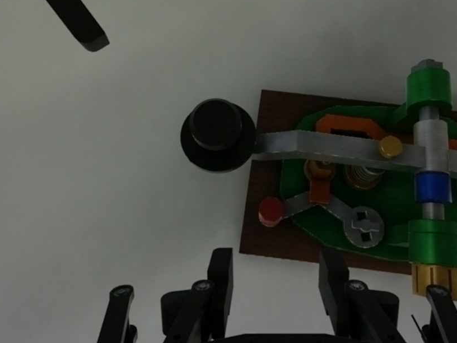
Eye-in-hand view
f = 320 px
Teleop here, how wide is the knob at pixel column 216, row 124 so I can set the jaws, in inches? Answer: ~1.0 in
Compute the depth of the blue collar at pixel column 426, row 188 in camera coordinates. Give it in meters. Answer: ~0.167 m
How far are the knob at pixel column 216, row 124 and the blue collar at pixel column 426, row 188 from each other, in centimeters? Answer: ~11.2 cm
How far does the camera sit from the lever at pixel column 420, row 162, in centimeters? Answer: ~17.1 cm
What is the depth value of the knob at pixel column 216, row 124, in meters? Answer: ~0.158 m
